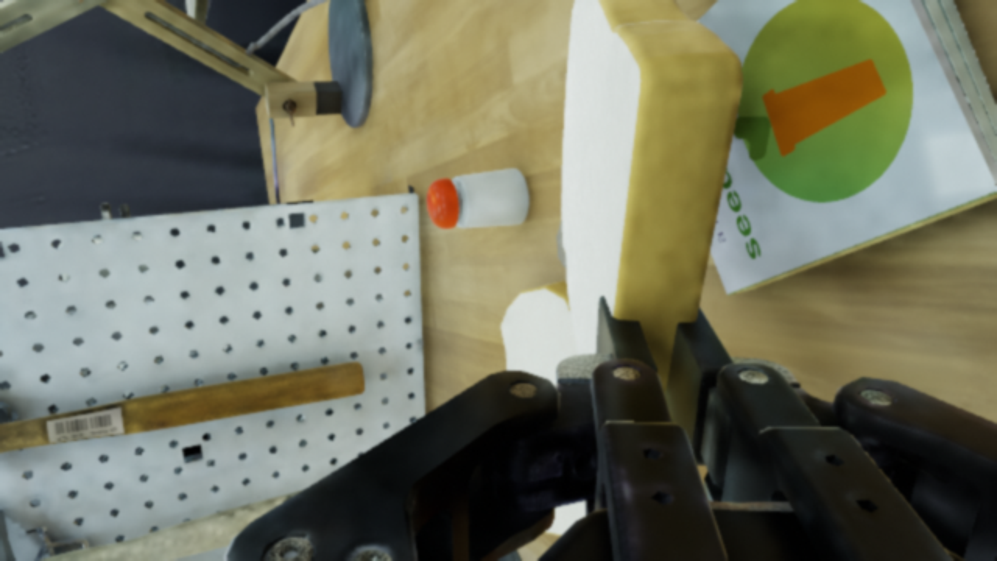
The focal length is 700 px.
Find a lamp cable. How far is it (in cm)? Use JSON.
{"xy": [296, 13], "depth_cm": 66.3}
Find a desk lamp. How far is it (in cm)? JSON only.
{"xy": [326, 95], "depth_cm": 73.5}
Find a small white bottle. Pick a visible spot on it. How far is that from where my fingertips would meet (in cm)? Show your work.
Where the fingertips would meet: at (644, 334), depth ≈ 16.8 cm
Small white bottle: at (479, 209), depth ≈ 40.2 cm
Forward = object depth - fingertip depth = 40.2 - 16.8 = 23.4 cm
Right of the fingertips ≈ -4.6 cm
Down from the fingertips ≈ -5.4 cm
Distance = √(forward² + right² + down²) = √(23.4² + (-4.6)² + (-5.4)²) = 24.5 cm
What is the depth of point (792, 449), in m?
0.094
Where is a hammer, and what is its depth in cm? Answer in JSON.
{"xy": [321, 385], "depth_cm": 56.9}
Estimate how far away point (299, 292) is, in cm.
57.4
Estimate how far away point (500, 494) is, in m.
0.122
